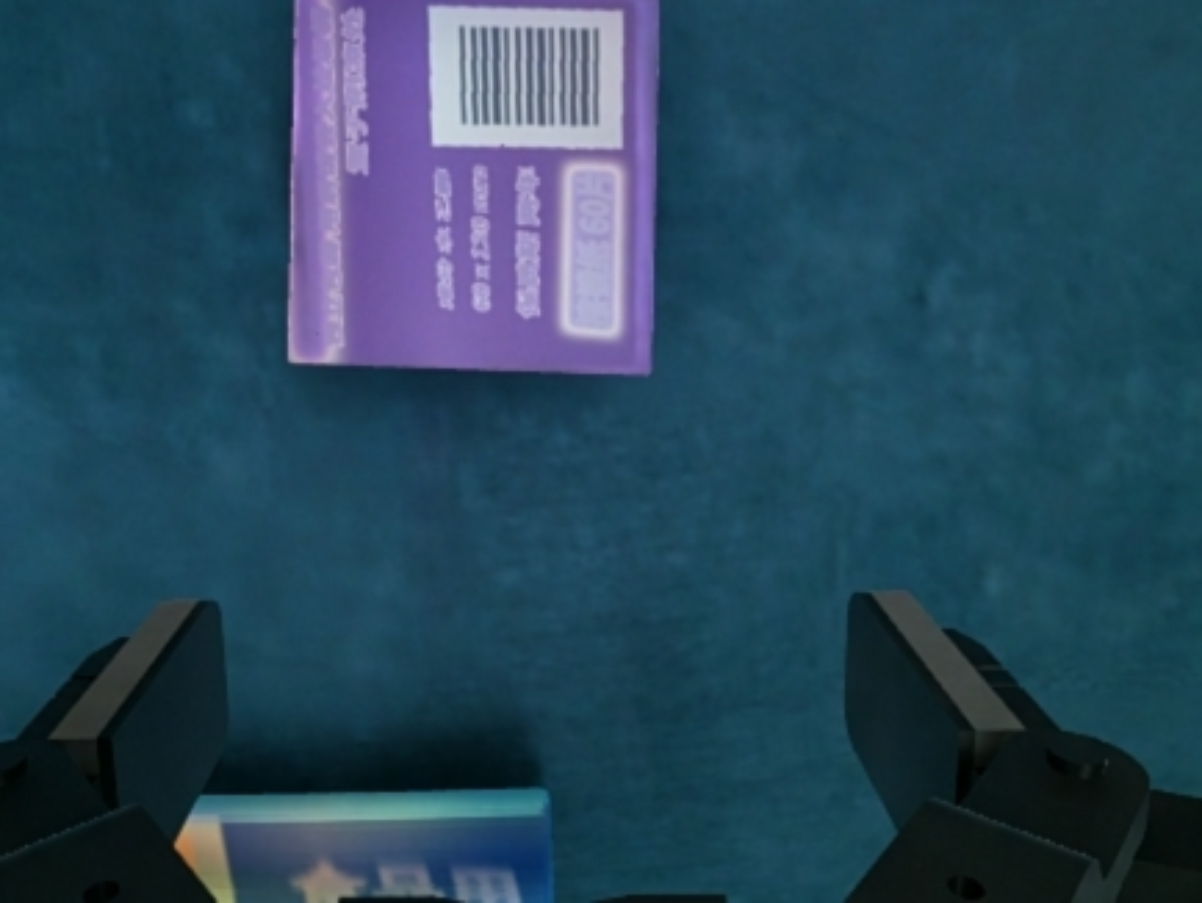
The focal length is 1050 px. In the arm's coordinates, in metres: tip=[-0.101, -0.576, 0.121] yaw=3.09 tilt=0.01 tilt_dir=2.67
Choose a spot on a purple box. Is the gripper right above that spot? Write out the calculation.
Purple box: pixel (436, 148)
Where the gripper would land: (530, 452)
Gap right in the image ≈ -0.016 m
Gap up in the image ≈ 0.069 m
Image right, in the arm's axes = (cos(yaw), sin(yaw)) = (cos(3.09), sin(3.09)) = (-0.999, 0.052)
Image up, in the arm's axes = (-sin(yaw), cos(yaw)) = (-0.052, -0.999)
Move = gap right · image right + gap up · image up = -0.016 · (-0.999, 0.052) + 0.069 · (-0.052, -0.999) = (0.012, -0.070) m
New position = tip + move = (-0.101, -0.576) + (0.012, -0.070) = (-0.089, -0.646) m
Distance to move = √(0.012² + (-0.070)²) = 0.071 m
Lined up (within 0.02 m)? 0.071 ≥ 0.02, so no
